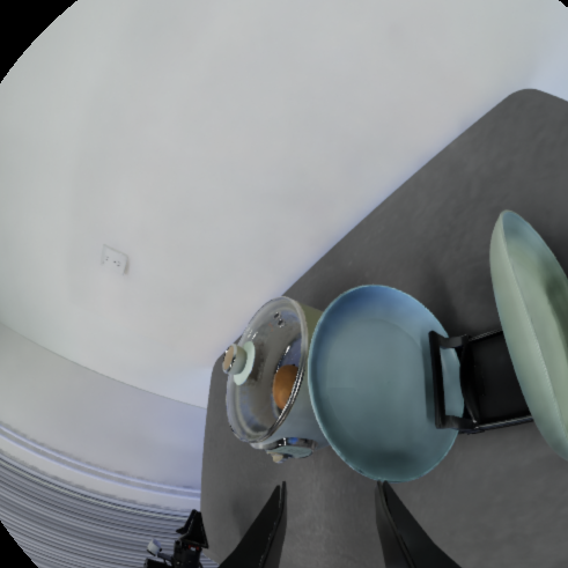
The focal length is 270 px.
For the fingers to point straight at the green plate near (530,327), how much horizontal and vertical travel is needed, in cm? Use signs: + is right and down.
(8.6, -6.4)
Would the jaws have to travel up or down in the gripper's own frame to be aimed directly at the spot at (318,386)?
down
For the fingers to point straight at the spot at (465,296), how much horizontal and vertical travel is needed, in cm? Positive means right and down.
(19.3, -0.3)
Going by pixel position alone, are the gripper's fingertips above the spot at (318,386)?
No
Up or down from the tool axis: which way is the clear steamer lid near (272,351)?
down
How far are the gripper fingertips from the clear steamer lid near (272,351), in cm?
26.3
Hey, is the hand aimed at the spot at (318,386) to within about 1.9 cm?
No
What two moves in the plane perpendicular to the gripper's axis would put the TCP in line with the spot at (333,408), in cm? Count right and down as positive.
(0.8, 5.6)
